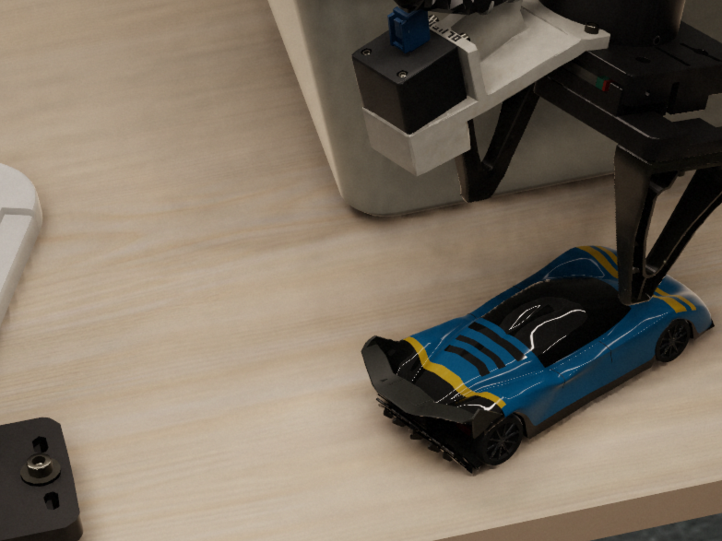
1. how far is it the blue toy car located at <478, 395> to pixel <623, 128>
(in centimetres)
13 cm.
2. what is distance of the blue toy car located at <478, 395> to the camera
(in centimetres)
126 cm.
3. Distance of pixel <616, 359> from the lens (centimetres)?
128 cm.
